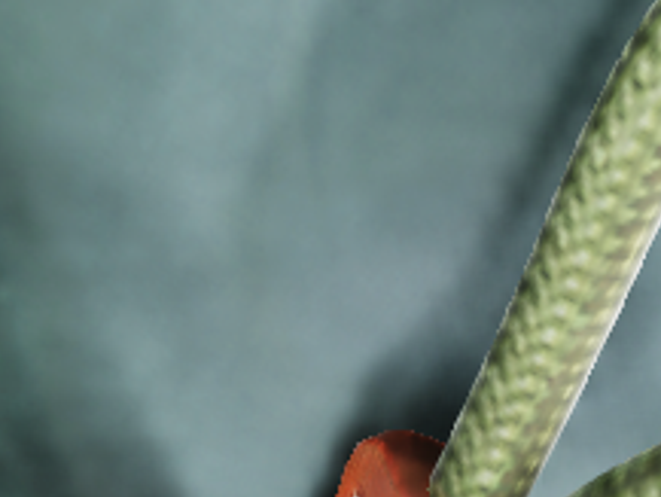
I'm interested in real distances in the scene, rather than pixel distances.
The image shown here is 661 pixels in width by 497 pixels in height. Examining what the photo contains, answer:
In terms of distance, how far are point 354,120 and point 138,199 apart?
0.61 inches

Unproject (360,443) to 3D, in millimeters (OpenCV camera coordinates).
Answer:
(2, 15, 106)

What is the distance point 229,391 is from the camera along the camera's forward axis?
0.345 feet

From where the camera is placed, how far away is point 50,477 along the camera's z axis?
10.9 cm

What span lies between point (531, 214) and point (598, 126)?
0.014 m

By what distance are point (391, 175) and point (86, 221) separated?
21mm

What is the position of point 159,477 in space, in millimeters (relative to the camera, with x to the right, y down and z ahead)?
(-13, 18, 111)

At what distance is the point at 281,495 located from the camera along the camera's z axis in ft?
0.373

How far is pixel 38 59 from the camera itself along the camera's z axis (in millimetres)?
84

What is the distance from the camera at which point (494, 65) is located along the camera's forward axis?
8.8 centimetres

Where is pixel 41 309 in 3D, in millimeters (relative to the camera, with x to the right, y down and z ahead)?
(-20, 4, 98)

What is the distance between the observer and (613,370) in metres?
0.108

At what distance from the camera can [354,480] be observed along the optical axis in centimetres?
10.7

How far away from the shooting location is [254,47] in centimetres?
8.5

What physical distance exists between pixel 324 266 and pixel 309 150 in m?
0.010

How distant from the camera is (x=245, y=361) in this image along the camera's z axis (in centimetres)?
10.3
